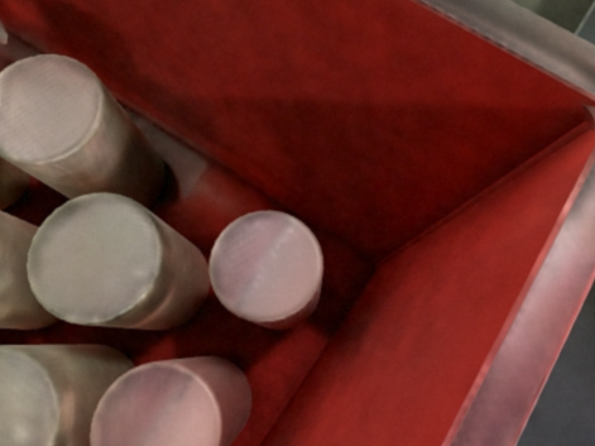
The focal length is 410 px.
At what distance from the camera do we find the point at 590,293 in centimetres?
21.6

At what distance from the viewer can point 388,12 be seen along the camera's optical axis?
0.389 ft

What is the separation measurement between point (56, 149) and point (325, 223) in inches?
5.25

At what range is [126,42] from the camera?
0.215 metres

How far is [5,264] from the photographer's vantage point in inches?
7.03

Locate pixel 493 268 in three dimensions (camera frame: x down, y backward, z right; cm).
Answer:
(1.2, -10.3, 5.2)

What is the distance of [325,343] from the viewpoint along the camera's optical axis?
22.5cm

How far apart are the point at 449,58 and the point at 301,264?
88mm

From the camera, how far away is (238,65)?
6.94 inches

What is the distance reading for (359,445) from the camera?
0.349 feet

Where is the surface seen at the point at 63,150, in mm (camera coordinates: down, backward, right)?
(-29, -178, -96)

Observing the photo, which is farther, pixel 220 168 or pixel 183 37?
pixel 220 168

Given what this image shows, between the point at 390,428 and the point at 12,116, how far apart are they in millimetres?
193

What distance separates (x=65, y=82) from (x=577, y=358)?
28.5cm

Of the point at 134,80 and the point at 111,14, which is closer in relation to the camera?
the point at 111,14

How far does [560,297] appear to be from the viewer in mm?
88

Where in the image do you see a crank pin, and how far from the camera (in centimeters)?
[167, 421], 14.6 centimeters

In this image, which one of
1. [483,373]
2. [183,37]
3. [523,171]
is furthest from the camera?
[183,37]
